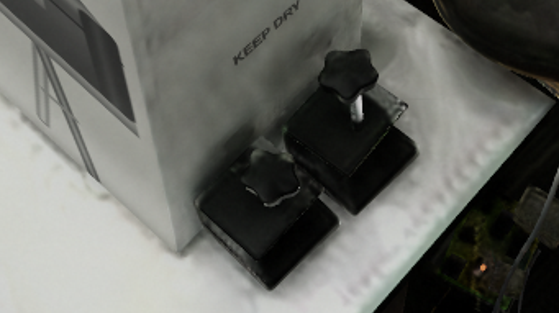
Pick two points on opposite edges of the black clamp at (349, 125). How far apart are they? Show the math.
Physical size ~ 10.9 cm
Opposite edges: (315, 91), (399, 175)
Apparent size = sqrt((399 - 315)**2 + (175 - 91)**2) = 119 px
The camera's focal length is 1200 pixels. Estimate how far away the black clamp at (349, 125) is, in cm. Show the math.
Distance from the camera = focal length * physical size / apparent size = 1200 * 10.9 / 119 = 109.9 cm
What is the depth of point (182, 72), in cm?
84.8
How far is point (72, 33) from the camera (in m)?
0.85
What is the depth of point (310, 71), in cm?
103.5
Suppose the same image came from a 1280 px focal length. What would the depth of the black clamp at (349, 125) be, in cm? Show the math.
Distance from the camera = focal length * physical size / apparent size = 1280 * 10.9 / 119 = 117.2 cm
